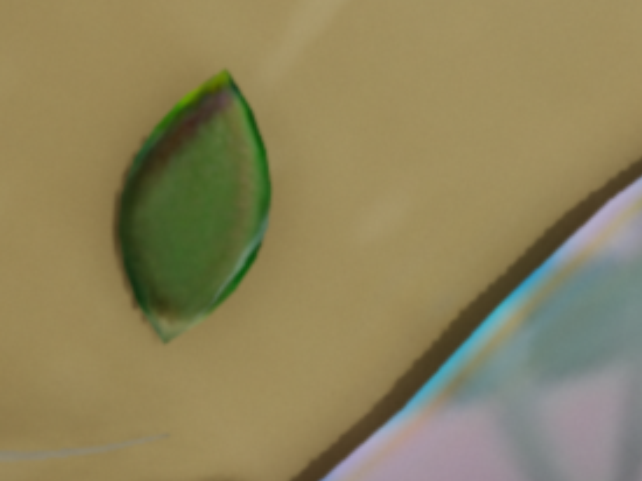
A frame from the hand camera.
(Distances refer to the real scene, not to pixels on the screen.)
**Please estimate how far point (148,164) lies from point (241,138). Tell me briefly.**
They're about 1.1 cm apart.

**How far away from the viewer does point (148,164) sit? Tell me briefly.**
16.8 cm or so.

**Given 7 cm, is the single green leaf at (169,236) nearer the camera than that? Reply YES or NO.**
NO

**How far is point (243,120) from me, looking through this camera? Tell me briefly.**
It's about 16.8 cm away.

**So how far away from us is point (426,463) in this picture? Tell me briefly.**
Somewhere near 17.3 cm.

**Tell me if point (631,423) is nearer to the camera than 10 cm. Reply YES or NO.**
NO

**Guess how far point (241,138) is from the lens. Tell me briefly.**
16.8 cm from the camera.

